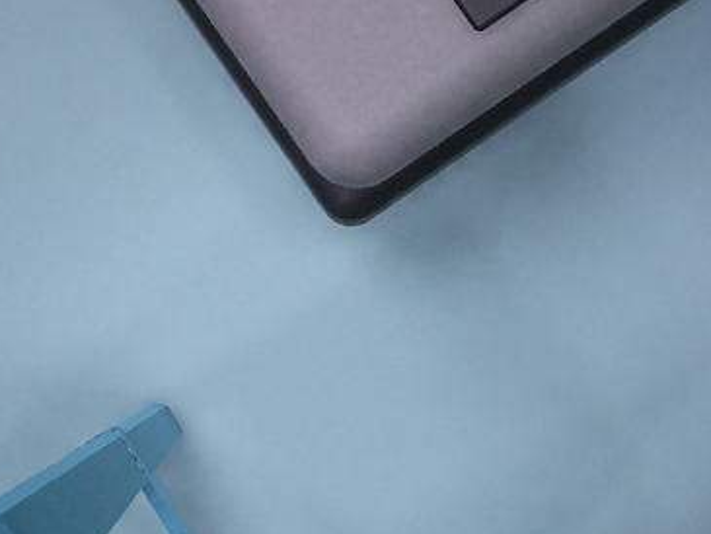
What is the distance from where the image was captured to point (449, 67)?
2.614ft

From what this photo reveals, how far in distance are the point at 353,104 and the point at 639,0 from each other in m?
0.221

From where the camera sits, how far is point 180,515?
32.64 inches

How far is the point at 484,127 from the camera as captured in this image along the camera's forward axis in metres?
0.888

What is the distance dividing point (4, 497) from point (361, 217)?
376 millimetres

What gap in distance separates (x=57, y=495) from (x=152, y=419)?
26.0 cm

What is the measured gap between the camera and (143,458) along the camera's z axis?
32.51 inches

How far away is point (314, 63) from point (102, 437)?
0.290 meters

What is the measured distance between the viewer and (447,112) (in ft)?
2.648

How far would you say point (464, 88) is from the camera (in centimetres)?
80.3

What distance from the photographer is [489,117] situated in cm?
88.5

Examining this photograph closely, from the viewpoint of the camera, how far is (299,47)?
2.621 ft

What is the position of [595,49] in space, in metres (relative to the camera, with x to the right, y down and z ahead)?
(0.180, -0.163, 0.893)

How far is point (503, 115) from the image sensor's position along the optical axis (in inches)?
35.05

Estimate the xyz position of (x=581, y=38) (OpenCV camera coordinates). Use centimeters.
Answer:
(15.8, -15.9, 82.8)

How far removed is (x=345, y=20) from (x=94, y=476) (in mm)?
341

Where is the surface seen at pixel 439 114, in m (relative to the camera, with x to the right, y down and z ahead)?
(0.057, -0.104, 0.805)
